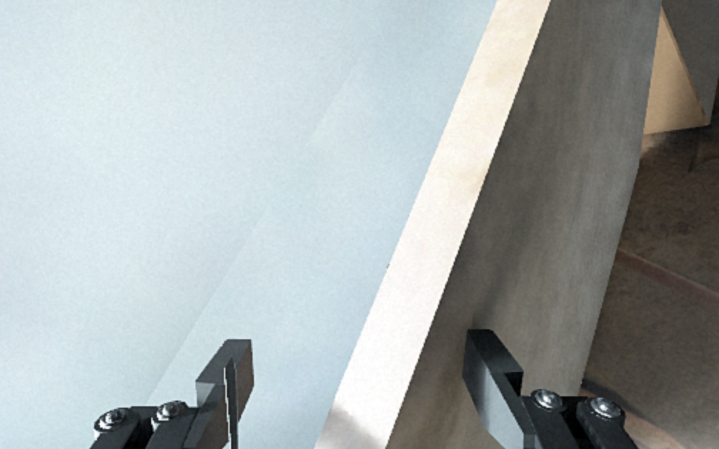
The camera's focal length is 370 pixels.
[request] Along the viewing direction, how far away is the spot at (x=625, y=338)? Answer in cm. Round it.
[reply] 48 cm.
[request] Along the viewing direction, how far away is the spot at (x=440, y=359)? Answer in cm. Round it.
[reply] 9 cm.
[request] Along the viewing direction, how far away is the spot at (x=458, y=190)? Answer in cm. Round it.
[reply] 9 cm.
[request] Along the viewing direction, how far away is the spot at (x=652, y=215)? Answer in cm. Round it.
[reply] 52 cm.
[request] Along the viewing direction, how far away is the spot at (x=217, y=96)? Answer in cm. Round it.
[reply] 65 cm.
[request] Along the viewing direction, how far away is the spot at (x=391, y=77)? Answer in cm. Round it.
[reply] 78 cm.
